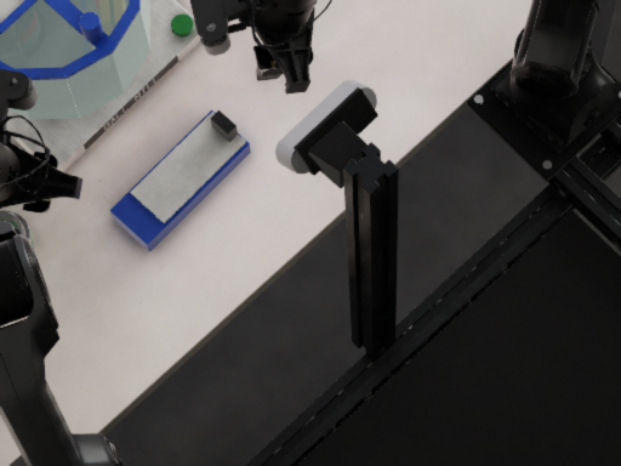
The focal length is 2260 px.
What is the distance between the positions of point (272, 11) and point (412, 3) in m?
0.237

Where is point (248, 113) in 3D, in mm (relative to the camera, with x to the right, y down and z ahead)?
(-62, -118, 2239)

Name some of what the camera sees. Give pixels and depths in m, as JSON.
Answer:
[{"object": "rectangular block", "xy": [183, 177], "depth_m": 2.190}]

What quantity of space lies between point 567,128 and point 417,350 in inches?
10.23

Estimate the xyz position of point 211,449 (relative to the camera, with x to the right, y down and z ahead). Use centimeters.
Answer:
(-12.7, 27.7, 290.1)

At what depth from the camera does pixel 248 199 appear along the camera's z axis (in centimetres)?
221.1

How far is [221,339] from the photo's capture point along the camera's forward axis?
2947 millimetres

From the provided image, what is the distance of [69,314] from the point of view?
218.0 centimetres

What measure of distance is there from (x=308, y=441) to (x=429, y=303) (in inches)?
7.00

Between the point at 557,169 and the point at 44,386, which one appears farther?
the point at 557,169

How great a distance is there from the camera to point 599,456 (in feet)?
6.968

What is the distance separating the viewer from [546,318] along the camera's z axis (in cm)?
216.7

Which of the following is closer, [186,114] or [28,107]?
[28,107]

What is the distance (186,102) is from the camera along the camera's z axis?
2245mm

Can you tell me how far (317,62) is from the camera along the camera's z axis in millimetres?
2254

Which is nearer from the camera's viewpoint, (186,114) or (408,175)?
(186,114)

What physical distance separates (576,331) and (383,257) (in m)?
0.332

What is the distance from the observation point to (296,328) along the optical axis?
2948mm
